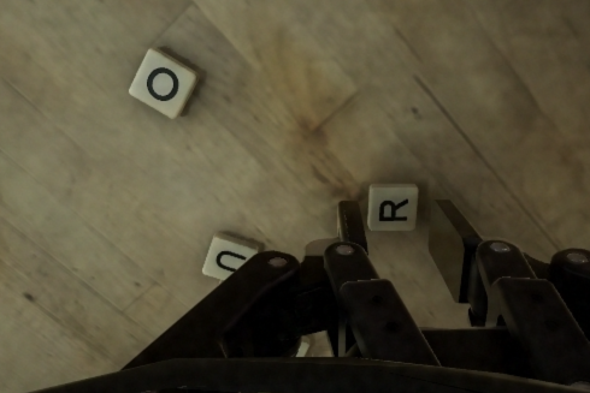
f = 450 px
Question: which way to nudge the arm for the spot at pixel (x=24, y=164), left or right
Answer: left

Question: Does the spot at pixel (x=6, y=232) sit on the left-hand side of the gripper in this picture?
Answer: Yes

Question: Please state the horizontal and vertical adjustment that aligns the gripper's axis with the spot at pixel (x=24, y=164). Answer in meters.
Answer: It's 0.142 m left and 0.021 m up in the gripper's frame.

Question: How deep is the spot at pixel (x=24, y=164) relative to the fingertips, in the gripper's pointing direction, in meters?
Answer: 0.013 m in the pointing direction.

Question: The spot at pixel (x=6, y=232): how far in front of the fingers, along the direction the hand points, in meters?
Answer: Still 0.013 m.

